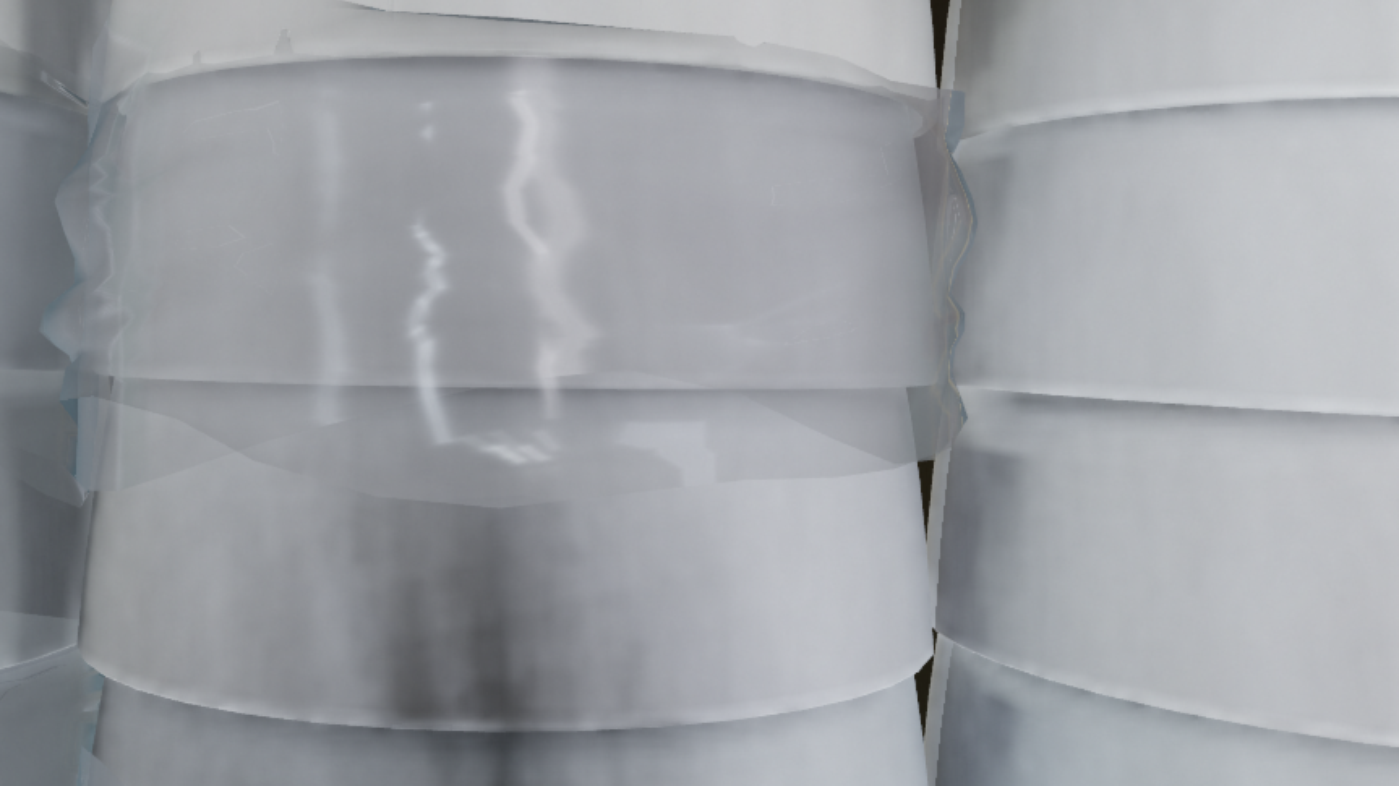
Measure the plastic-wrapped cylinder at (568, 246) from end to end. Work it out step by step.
Real size: about 11.0 cm
Endpoints: (61, 225), (961, 264)
Apparent size = sqrt((961 - 61)^2 + (264 - 225)^2) = 901 px
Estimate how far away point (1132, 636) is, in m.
0.18
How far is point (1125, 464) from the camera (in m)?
0.18
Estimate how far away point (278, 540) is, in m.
0.16
